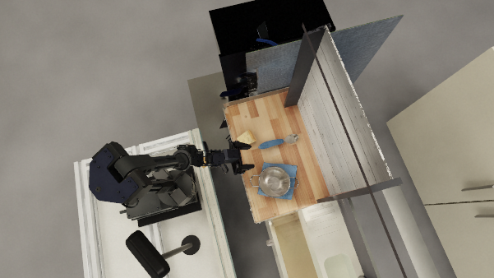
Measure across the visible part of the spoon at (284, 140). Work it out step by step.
Actual size ~ 13.3 cm
Edge pixels: (259, 148), (298, 137)
Apparent size = sqrt((298 - 259)**2 + (148 - 137)**2) = 41 px
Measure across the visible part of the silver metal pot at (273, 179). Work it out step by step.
Actual size ~ 9.2 cm
Edge pixels: (266, 194), (282, 169)
Apparent size = sqrt((282 - 266)**2 + (194 - 169)**2) = 30 px
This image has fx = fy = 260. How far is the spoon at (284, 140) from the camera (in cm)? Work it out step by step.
Depth = focal length * actual size / apparent size = 260 * 13.3 / 41 = 84.3 cm
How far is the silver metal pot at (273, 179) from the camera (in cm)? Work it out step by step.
Depth = focal length * actual size / apparent size = 260 * 9.2 / 30 = 79.7 cm
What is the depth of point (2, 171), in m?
1.355
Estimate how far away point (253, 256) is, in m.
1.236
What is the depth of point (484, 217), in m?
0.914
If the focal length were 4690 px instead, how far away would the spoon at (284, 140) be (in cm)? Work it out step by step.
Depth = focal length * actual size / apparent size = 4690 * 13.3 / 41 = 1521.4 cm
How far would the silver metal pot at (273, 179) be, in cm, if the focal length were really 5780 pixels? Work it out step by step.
Depth = focal length * actual size / apparent size = 5780 * 9.2 / 30 = 1772.5 cm
